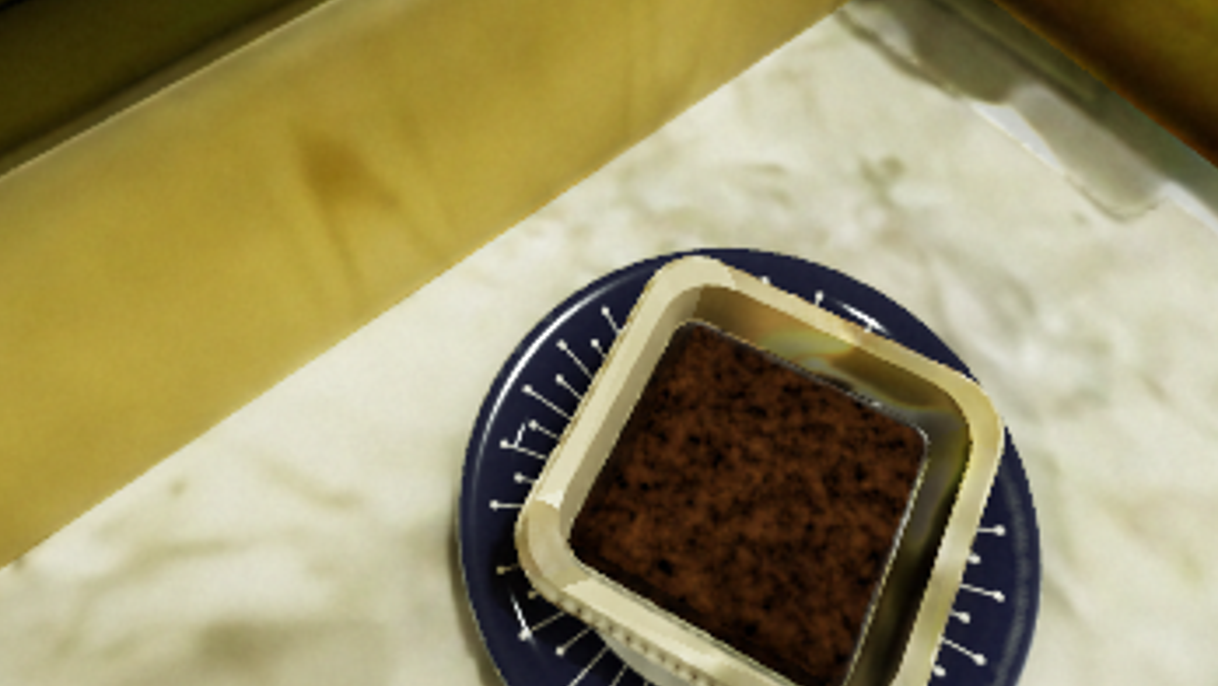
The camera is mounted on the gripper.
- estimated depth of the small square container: 0.190 meters.
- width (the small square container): 0.090 meters.
